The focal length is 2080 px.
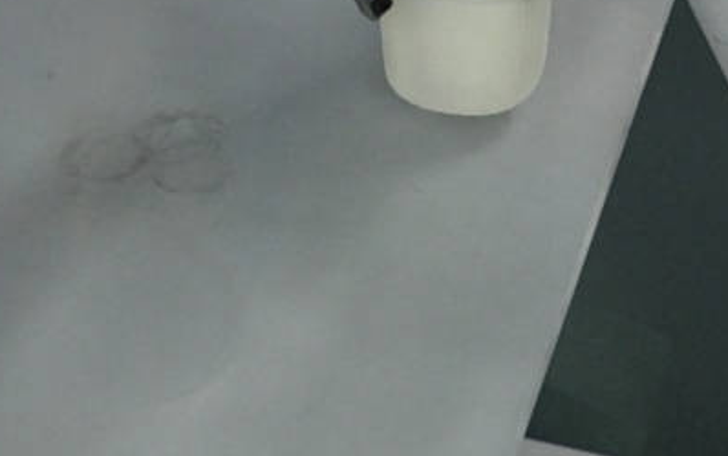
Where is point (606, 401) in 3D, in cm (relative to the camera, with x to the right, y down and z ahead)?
(29.1, 20.9, 251.1)

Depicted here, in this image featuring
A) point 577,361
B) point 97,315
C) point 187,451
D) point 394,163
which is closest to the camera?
point 187,451

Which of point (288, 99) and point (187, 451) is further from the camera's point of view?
point (288, 99)

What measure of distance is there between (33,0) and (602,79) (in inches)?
19.57

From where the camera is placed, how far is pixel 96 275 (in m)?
1.539

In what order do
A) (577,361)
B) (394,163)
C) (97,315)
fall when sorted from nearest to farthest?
1. (97,315)
2. (394,163)
3. (577,361)

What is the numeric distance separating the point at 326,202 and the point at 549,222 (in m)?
0.170

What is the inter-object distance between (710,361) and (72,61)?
110.1 centimetres

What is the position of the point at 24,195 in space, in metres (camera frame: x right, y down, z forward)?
(-0.263, -0.025, 1.608)

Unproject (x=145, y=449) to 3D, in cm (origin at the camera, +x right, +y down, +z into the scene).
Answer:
(-14.8, 15.0, 141.1)

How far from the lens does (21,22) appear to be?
1.774 meters

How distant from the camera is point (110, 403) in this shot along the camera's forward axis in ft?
4.734

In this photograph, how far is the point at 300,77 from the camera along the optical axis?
1.705 meters

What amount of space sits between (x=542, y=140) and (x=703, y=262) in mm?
1095

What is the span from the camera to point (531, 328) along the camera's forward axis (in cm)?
148.3

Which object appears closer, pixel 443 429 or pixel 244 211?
pixel 443 429

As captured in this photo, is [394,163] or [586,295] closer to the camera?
[394,163]

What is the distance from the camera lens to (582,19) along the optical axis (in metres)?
1.750

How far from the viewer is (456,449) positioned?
1402 millimetres

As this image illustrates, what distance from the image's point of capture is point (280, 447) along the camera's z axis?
1408 millimetres

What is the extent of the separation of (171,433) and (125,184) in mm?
265

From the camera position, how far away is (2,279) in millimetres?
1539

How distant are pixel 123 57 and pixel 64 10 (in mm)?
90
